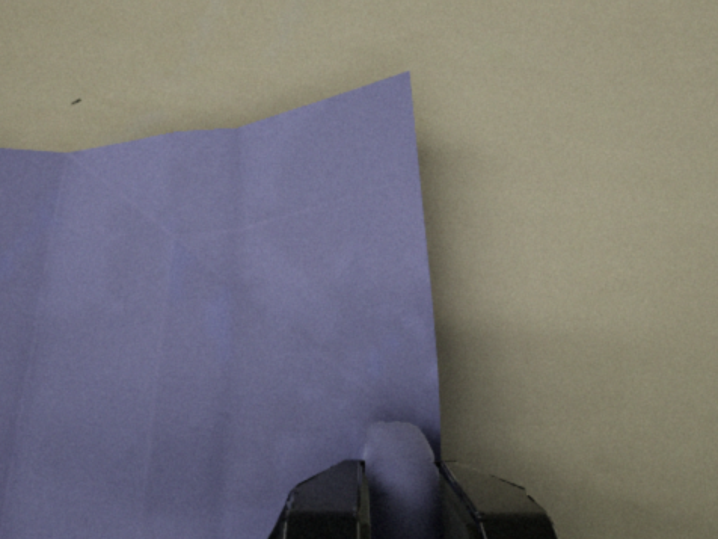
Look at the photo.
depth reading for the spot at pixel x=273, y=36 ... 7.0 inches
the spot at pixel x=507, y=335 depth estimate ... 5.8 inches
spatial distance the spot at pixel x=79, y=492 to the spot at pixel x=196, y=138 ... 2.7 inches
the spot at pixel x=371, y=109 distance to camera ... 5.6 inches
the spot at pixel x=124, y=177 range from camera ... 6.1 inches
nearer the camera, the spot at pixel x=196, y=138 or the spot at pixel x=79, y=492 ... the spot at pixel x=79, y=492
